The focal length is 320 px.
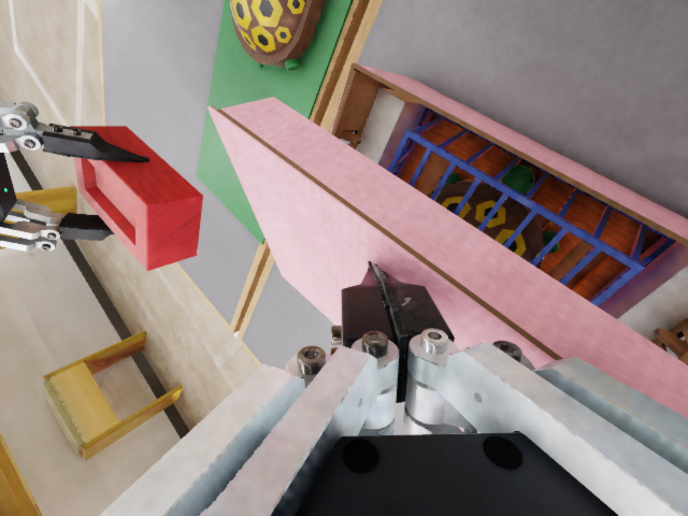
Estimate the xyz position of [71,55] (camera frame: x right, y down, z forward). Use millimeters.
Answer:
(-983, -731, 1161)

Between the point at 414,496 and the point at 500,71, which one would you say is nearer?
the point at 414,496

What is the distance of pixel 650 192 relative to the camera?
0.200m

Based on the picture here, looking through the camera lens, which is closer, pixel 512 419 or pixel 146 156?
pixel 512 419

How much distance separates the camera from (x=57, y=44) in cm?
120.2

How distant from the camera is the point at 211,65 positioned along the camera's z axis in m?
0.398

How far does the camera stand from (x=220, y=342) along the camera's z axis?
45.70 inches

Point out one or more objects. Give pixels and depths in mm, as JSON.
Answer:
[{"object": "red rectangular block", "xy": [158, 220], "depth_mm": 226}, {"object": "cage", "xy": [629, 272], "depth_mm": 164}, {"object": "stool", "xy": [80, 407], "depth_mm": 1319}]

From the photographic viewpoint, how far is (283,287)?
1.477ft

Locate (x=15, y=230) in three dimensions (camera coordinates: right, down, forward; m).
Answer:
(-0.239, -0.020, 0.234)

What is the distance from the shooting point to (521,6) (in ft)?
0.686

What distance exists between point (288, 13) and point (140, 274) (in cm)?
146.5

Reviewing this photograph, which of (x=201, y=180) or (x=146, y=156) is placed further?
(x=201, y=180)

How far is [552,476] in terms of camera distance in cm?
4.1

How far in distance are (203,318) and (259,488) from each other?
127.3 centimetres

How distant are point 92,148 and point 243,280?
0.990 feet

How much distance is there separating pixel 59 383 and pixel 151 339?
1.208ft

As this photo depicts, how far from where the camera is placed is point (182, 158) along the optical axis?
0.501 meters
